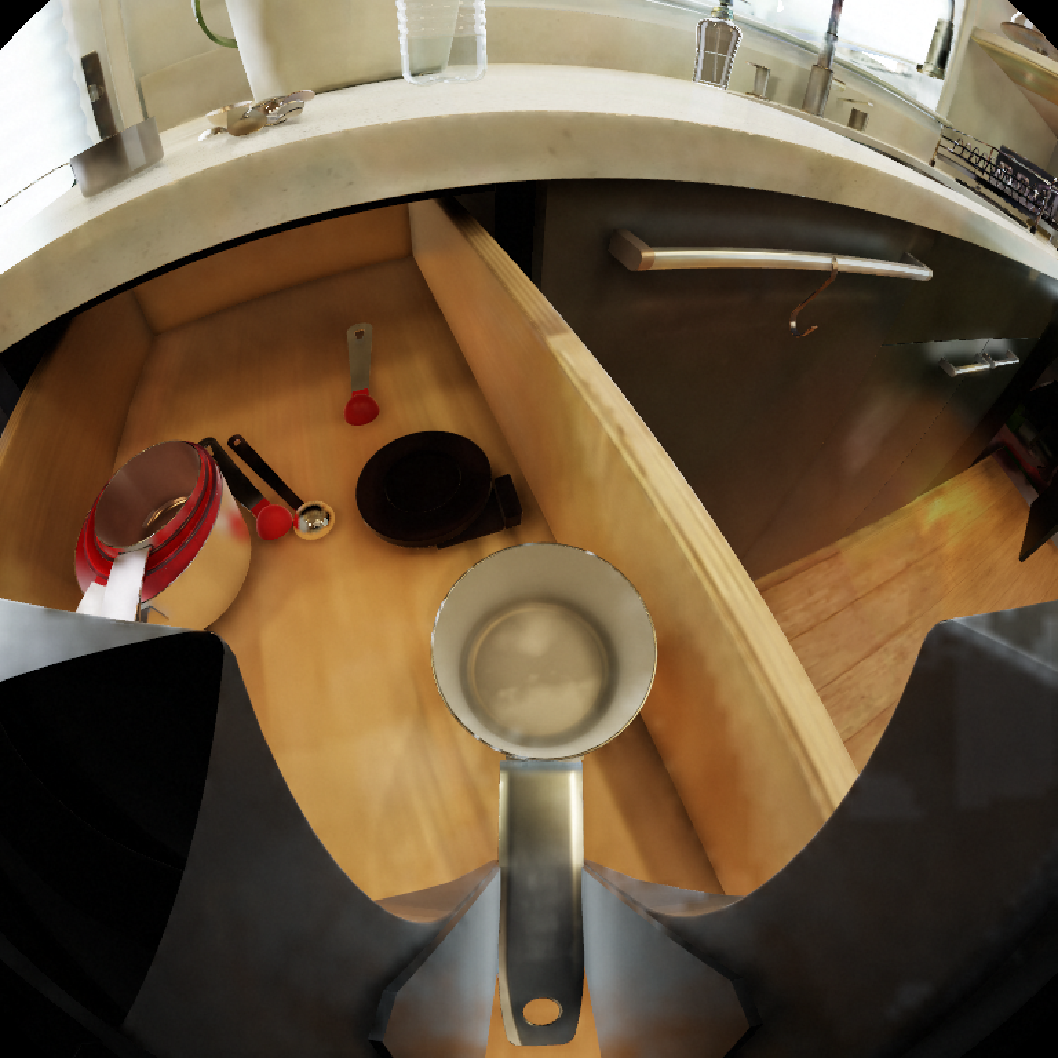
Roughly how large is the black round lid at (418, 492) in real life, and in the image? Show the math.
Physical size ≈ 6.1 cm
Opposite edges: (359, 511), (491, 471)
Size in pixels = √((491 - 359)² + (511 - 471)²) = 138 px
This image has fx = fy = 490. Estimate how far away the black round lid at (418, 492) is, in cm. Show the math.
Distance from the camera = focal length × physical size / size in pixels = 490 × 6.1 / 138 = 21.7 cm
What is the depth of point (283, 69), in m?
0.26
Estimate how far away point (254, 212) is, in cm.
15.1
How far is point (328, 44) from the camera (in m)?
0.26
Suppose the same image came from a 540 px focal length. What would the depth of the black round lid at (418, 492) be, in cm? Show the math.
Distance from the camera = focal length × physical size / size in pixels = 540 × 6.1 / 138 = 23.9 cm
